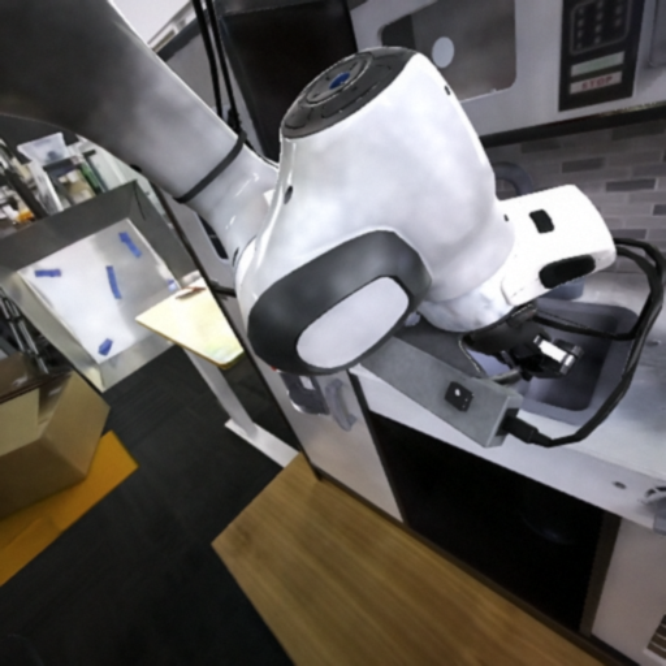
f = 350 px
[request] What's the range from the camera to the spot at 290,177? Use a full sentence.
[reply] Relative to the camera, the spot at 290,177 sits at a depth of 17.2 cm.
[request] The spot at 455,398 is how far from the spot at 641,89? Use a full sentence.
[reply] The segment joining the spot at 641,89 and the spot at 455,398 has a length of 26.6 cm.
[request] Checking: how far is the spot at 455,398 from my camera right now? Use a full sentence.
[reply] From the lens, the spot at 455,398 is about 23.9 cm away.
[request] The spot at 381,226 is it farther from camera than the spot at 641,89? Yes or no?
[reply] no
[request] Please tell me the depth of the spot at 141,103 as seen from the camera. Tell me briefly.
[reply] The scene depth at the spot at 141,103 is 19.8 cm.
